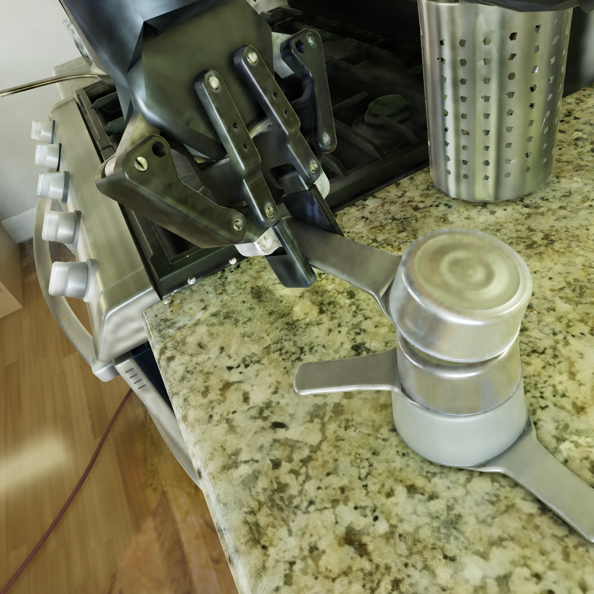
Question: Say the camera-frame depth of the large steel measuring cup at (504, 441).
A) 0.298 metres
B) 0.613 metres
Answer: A

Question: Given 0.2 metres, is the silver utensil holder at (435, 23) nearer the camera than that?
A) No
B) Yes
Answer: A

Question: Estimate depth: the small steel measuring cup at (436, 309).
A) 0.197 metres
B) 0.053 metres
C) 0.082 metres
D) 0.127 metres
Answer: A

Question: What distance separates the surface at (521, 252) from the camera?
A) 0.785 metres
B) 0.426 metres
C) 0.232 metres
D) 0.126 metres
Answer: B

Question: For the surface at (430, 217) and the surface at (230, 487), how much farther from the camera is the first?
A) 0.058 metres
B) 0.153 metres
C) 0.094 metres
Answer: B

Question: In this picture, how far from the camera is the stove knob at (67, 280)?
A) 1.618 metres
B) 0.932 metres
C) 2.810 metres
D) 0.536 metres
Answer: D

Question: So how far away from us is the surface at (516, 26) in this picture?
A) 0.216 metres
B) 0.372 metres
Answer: B

